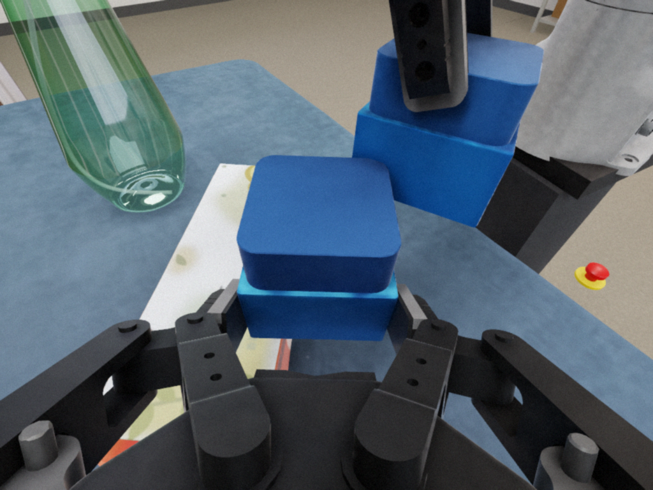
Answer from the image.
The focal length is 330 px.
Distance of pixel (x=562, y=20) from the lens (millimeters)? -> 333
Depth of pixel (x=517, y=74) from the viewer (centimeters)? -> 11.6
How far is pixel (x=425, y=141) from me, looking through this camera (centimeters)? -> 13.4
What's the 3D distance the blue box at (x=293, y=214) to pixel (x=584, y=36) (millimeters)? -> 367
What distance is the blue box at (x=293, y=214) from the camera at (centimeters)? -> 12.5
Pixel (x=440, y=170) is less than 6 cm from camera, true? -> no
